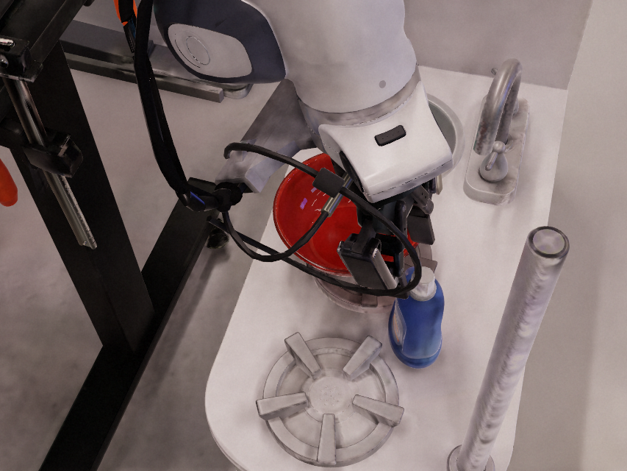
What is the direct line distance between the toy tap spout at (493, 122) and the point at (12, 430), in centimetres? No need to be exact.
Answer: Approx. 87cm.
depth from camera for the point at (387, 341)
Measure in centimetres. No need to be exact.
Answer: Approx. 87cm.
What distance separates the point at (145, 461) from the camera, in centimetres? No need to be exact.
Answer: Approx. 126cm.
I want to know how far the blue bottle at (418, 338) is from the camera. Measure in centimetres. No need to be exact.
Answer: Approx. 80cm.
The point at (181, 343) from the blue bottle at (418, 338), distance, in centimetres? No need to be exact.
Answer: Approx. 65cm.
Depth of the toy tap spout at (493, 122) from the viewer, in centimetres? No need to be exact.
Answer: Approx. 86cm.
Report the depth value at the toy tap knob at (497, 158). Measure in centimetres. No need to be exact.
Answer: Approx. 94cm.
